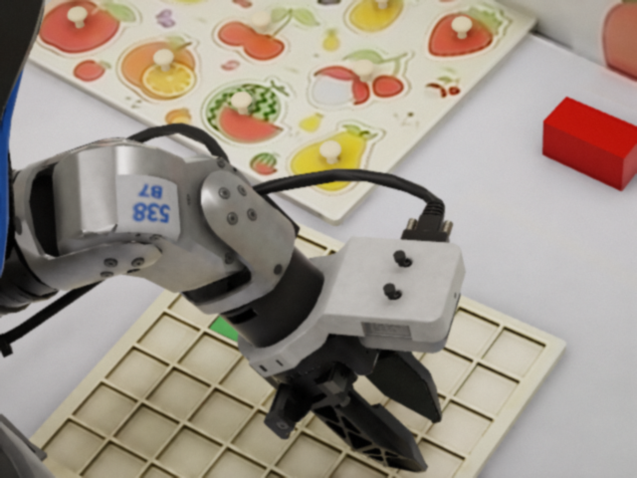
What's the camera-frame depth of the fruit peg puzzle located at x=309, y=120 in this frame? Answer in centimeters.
Around 108.2 centimeters.

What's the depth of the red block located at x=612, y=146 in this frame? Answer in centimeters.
Around 101.4 centimeters.

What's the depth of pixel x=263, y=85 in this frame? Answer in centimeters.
Around 110.7 centimeters.

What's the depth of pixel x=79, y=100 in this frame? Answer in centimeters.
Around 112.1 centimeters.

